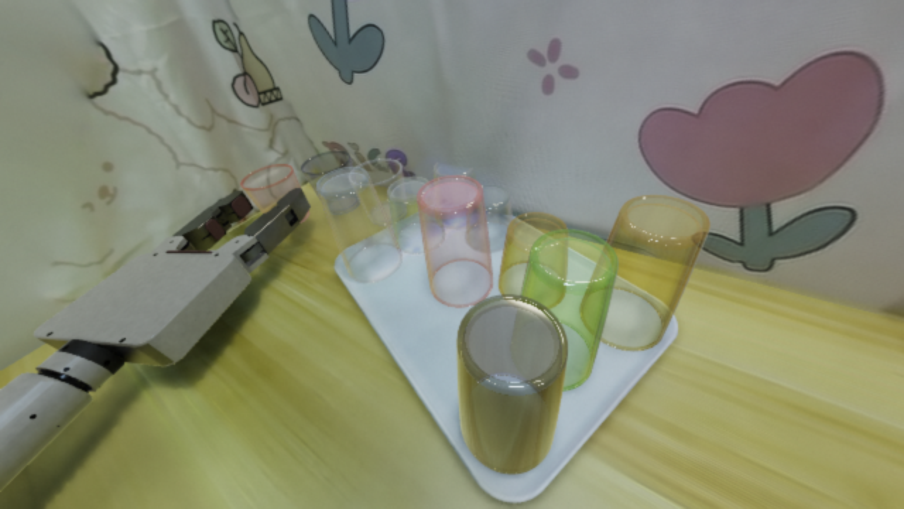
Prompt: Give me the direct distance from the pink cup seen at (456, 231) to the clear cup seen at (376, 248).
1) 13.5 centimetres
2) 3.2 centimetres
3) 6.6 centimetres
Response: 1

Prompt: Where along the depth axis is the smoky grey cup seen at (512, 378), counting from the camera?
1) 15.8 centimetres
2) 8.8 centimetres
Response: 1

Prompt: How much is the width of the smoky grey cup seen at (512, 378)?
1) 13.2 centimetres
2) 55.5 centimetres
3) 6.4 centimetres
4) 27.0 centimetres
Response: 3

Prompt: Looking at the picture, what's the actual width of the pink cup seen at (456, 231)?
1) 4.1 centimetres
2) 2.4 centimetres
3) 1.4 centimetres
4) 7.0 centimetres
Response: 4

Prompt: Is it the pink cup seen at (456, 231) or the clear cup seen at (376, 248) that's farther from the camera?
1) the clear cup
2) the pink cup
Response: 1

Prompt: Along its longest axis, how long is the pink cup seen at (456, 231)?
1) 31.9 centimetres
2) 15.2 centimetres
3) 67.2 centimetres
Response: 2

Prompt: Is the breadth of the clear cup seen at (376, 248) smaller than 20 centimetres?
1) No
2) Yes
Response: 2

